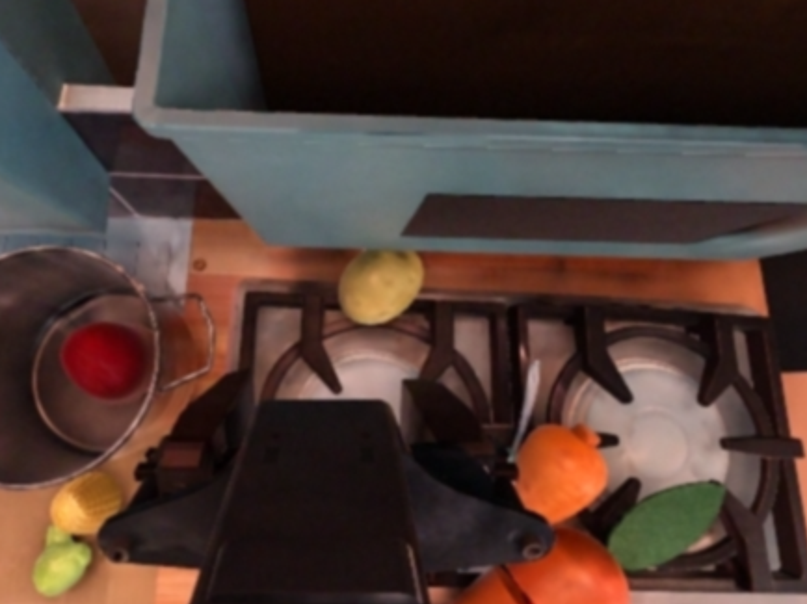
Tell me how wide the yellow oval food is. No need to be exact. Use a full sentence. The yellow oval food is approximately 4 centimeters in width.
